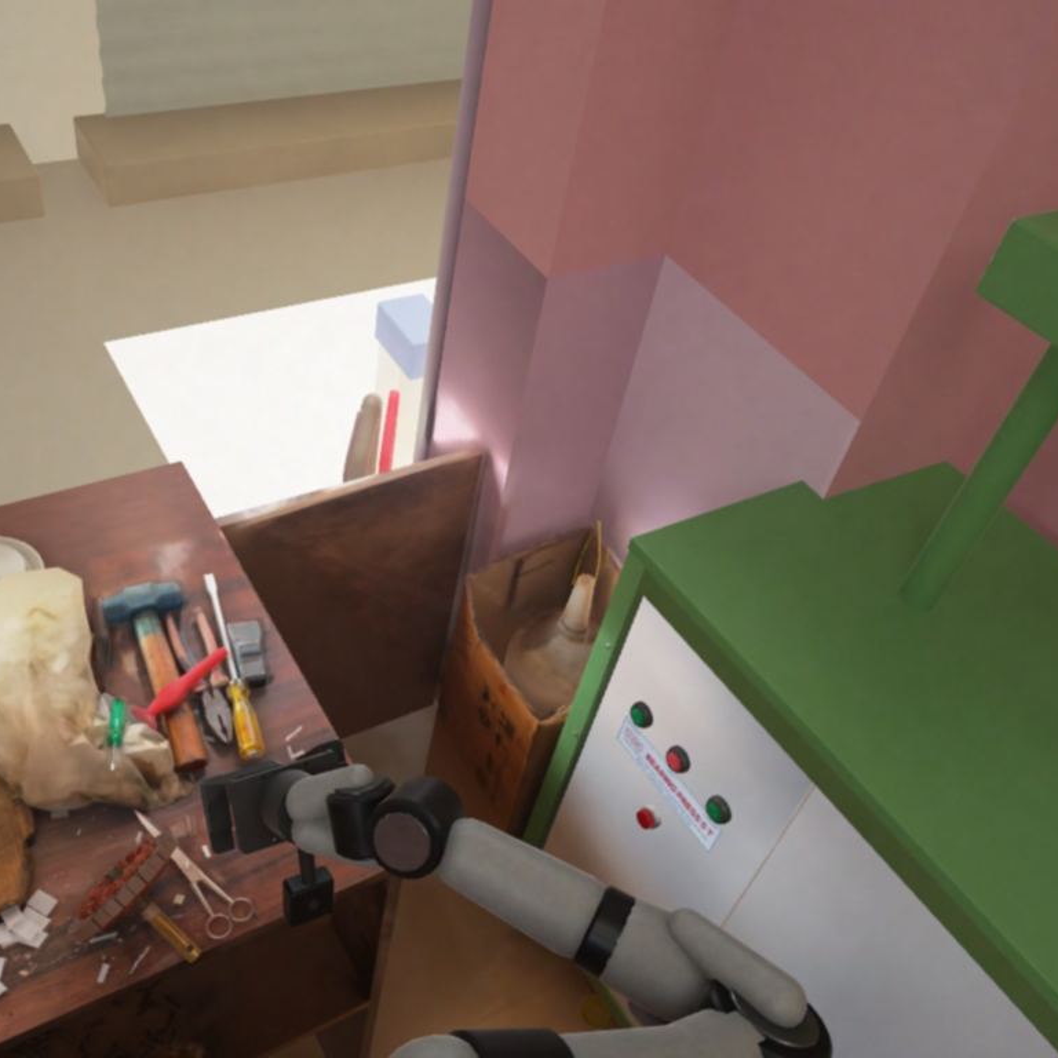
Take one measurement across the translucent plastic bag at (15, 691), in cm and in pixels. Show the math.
True size ≈ 25.8 cm
Edges: (4, 576), (26, 803)
Apparent size = √((26 - 4)² + (803 - 576)²) = 228 px
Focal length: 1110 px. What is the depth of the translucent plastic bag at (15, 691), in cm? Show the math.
Distance from the camera = focal length · true size / apparent size = 1110 · 25.8 / 228 = 125.6 cm
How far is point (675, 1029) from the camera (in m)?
0.701
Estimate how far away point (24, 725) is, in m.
1.187
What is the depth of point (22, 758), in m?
1.182
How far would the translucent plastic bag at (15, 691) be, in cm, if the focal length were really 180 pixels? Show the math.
Distance from the camera = focal length · true size / apparent size = 180 · 25.8 / 228 = 20.4 cm
